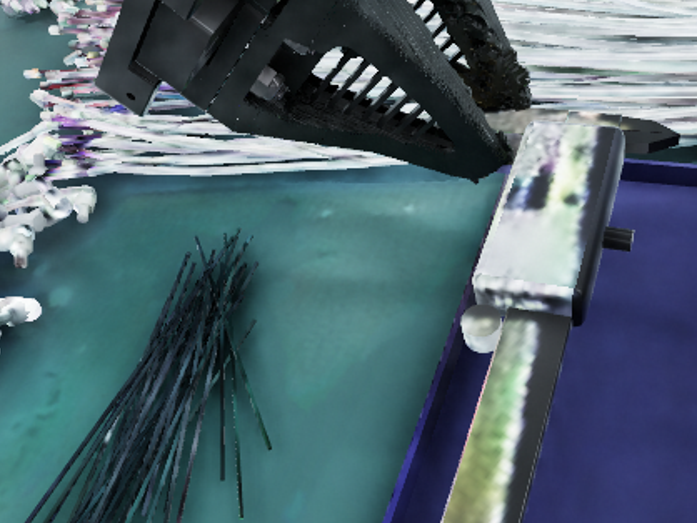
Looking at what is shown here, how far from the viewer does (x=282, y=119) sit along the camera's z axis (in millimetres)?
202

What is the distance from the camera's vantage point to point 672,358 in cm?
20.8

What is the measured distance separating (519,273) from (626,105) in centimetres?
13.8

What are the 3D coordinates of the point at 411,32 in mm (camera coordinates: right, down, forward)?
(15, -55, 175)

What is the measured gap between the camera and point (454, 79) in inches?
7.37

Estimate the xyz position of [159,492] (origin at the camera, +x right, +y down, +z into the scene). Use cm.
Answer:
(-5.8, 7.1, 22.6)

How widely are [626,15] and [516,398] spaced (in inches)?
8.16

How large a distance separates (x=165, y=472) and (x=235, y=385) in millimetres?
34

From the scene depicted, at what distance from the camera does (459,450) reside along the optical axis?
0.682ft

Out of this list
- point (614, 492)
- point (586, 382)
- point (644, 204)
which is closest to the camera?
point (614, 492)

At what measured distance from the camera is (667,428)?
0.639 ft

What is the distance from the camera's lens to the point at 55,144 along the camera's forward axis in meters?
0.336

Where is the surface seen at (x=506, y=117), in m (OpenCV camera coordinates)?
(0.049, -0.044, 0.220)

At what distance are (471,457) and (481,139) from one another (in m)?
0.088

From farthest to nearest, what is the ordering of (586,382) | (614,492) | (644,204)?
1. (644,204)
2. (586,382)
3. (614,492)

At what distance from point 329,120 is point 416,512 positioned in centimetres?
11.3

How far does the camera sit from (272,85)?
0.629ft

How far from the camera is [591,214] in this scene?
0.581 feet

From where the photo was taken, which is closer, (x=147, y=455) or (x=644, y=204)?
(x=147, y=455)

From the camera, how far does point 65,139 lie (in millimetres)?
352

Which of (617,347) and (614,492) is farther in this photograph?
(617,347)

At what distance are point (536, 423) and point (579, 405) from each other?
0.060 meters
